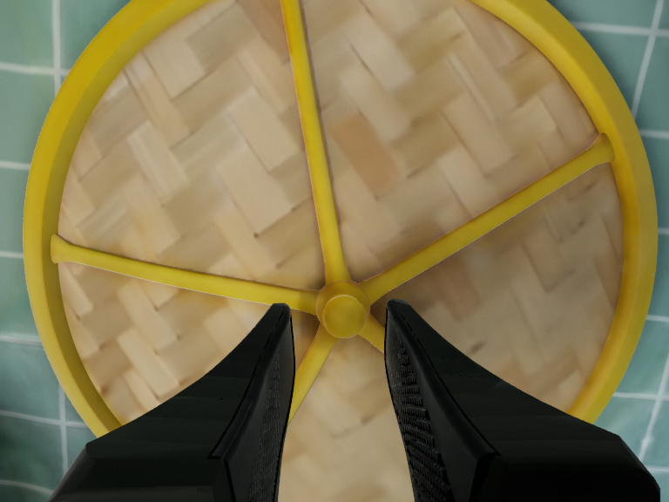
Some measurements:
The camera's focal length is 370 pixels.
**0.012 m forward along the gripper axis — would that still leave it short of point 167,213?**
Yes.

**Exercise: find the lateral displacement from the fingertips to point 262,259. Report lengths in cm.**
2.5 cm to the left.

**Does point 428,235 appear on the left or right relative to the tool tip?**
Right.

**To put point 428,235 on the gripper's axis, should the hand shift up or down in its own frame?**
Up.

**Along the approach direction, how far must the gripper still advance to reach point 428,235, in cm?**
2.0 cm.

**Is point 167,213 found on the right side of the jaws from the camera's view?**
No.

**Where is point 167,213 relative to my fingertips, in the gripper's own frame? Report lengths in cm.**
6.0 cm to the left, then 2.8 cm up, then 3.0 cm forward.

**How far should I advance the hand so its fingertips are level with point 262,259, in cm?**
1.8 cm.

